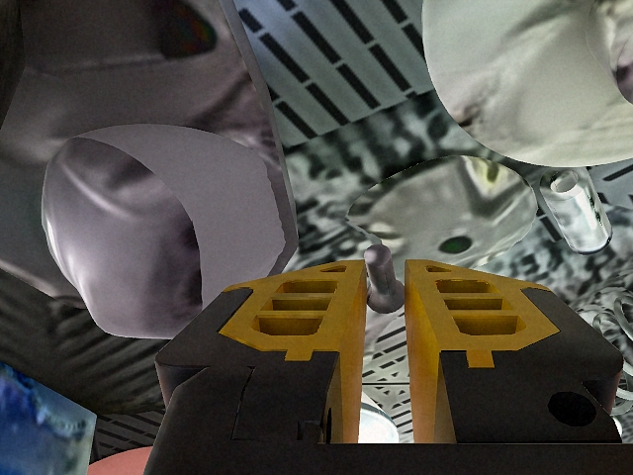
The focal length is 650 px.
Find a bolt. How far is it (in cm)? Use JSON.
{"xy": [384, 297], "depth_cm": 15.2}
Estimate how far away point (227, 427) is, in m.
0.074
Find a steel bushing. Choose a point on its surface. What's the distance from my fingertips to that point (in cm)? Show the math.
Where the fingertips would meet: at (385, 281), depth ≈ 15.6 cm
Steel bushing: at (584, 236), depth ≈ 33.0 cm
Ahead = object depth − fingertip depth = 33.0 − 15.6 = 17.4 cm
Right of the fingertips ≈ 10.2 cm
Down from the fingertips ≈ -1.1 cm
Straight-line distance = √(ahead² + right² + down²) = √(17.4² + 10.2² + (-1.1)²) = 20.2 cm
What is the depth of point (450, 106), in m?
0.221
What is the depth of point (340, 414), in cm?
9.6
